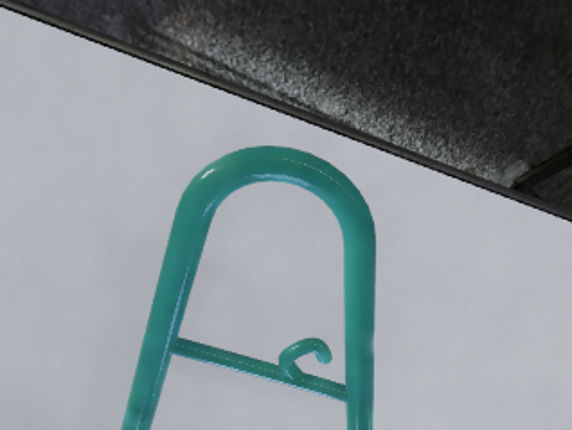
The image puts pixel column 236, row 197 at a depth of 18.6 cm.
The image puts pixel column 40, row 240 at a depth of 20.0 cm.
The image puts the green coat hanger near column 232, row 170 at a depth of 9.5 cm.
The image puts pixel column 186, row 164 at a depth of 18.4 cm.
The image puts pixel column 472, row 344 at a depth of 19.7 cm.
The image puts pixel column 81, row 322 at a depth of 21.1 cm.
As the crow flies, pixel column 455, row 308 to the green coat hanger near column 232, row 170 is 14.3 cm.
